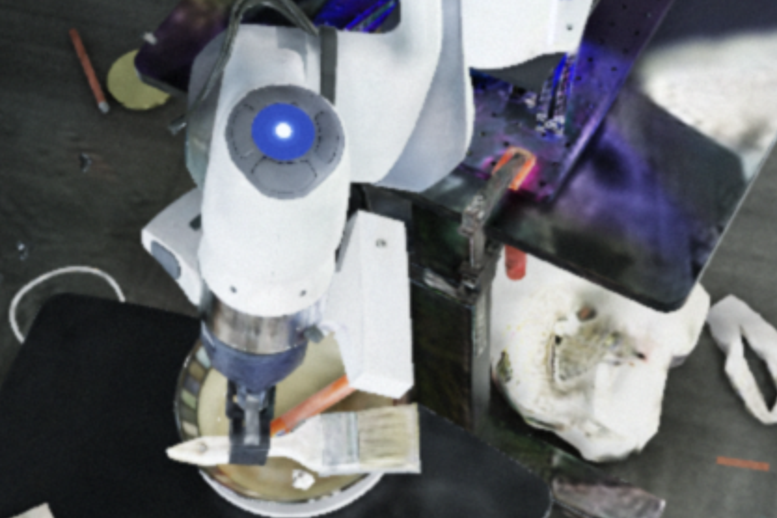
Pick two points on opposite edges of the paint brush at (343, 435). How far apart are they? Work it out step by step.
Real size ~ 5.4 cm
Edge pixels: (342, 411), (345, 474)
Apparent size = sqrt((345 - 342)**2 + (474 - 411)**2) = 63 px
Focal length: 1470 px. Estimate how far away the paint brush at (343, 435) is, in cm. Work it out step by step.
Distance = focal length * real size / apparent size = 1470 * 5.4 / 63 = 126.0 cm
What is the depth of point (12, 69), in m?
2.479
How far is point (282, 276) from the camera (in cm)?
88.6
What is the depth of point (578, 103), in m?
1.394
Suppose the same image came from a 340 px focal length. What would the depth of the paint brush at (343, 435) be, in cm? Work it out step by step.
Distance = focal length * real size / apparent size = 340 * 5.4 / 63 = 29.1 cm
